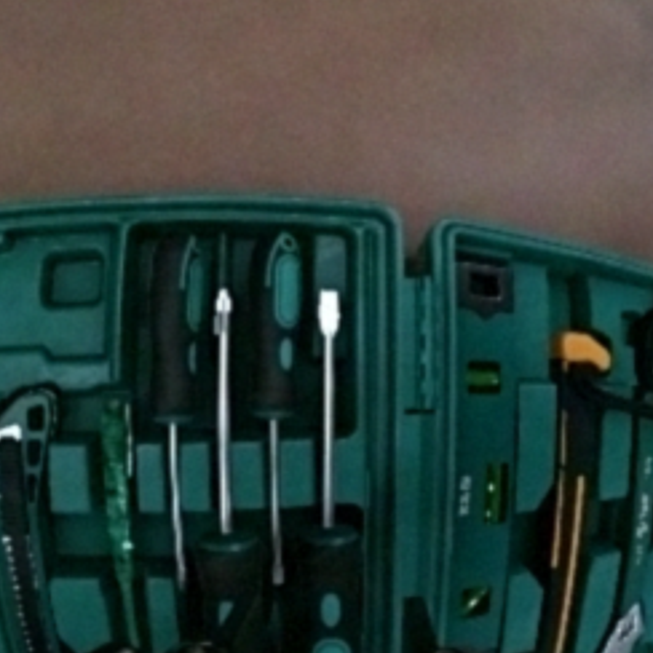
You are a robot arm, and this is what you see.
quick check: the tape measure at [651, 338] or point [467, 509] closer to cam?
point [467, 509]
What's the front-to-back distance from point [485, 453] to point [389, 148], relative to the camera? (Unit: centimetres)
4.8
What depth would a depth sensor at the camera report for the hammer at [574, 477]? (Unit: centimetres)
23.0
The level at [480, 536] closer than 10 cm to the lens? (Y/N)
N
